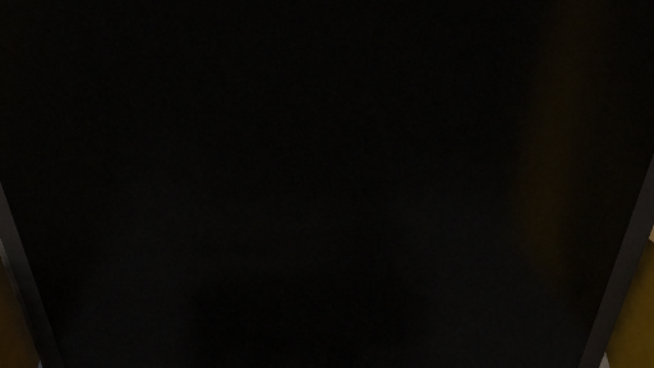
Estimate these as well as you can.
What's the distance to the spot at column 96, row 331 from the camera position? approx. 8.6 cm
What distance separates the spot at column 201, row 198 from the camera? approx. 7.4 cm
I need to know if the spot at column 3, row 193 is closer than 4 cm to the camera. nope
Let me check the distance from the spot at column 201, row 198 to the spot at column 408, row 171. approx. 2.1 cm
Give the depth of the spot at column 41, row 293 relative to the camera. approx. 8.2 cm
